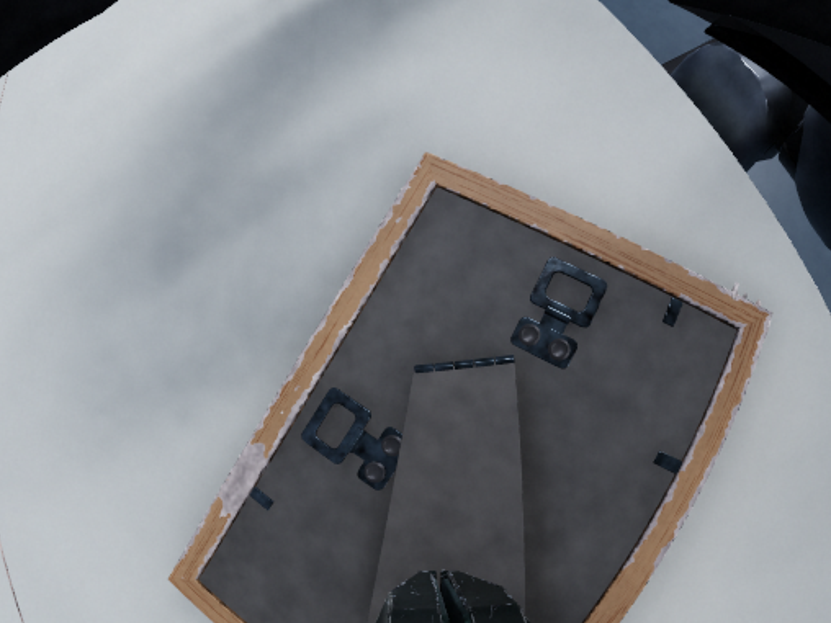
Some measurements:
TCP to the point at column 46, row 200 along tool axis - 152 mm.
the point at column 797, row 597 distance along gripper axis - 13 mm.
pre-approach fingertip alignment for the point at column 805, row 329 - Right 134 mm; up 41 mm.
